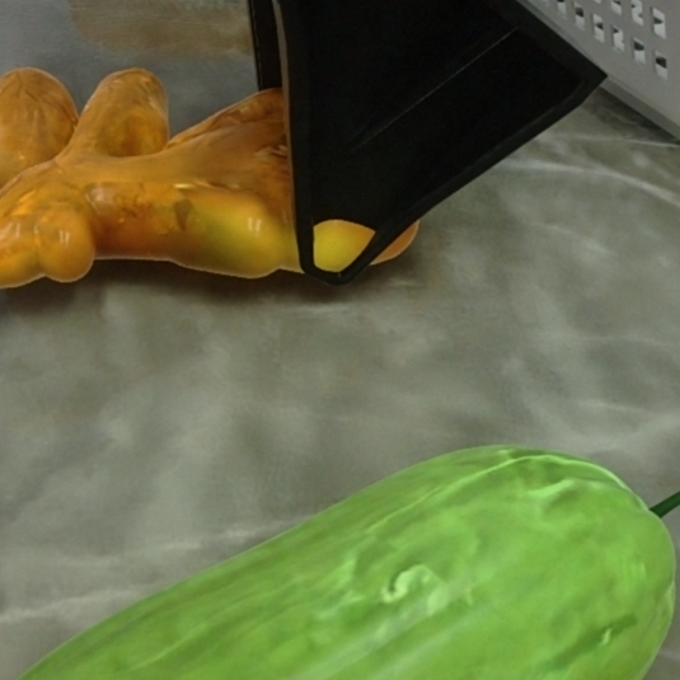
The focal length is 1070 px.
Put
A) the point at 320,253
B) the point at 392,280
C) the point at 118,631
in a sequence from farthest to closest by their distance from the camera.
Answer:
the point at 392,280, the point at 320,253, the point at 118,631

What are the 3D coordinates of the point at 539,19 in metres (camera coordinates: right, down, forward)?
(0.037, -0.060, 0.197)

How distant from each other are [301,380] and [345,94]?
0.06 meters

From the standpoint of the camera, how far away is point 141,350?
0.25m

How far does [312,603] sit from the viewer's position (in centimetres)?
13.8

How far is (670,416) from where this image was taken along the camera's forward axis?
22.8 cm

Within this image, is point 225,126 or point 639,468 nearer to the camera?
point 639,468

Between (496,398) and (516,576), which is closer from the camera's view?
(516,576)

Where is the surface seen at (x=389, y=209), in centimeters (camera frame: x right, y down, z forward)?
(1.1, -3.0, 24.1)

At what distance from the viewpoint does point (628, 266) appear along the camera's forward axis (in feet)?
0.89

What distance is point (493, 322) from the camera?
25.4cm

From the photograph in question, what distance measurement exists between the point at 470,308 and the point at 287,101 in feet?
0.24

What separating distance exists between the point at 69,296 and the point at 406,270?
0.276 ft

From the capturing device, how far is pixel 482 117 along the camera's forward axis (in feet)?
0.75

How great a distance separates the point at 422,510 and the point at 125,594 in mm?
70

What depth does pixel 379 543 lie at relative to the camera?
145 millimetres

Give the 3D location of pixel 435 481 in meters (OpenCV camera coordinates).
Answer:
(0.014, 0.021, 0.156)

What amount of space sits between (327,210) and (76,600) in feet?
0.32

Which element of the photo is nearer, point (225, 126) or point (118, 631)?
point (118, 631)

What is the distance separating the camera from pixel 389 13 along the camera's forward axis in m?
0.21

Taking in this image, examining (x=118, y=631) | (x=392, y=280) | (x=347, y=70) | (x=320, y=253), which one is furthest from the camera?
(x=392, y=280)

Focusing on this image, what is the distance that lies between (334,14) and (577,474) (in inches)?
4.06

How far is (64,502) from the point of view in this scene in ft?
0.69
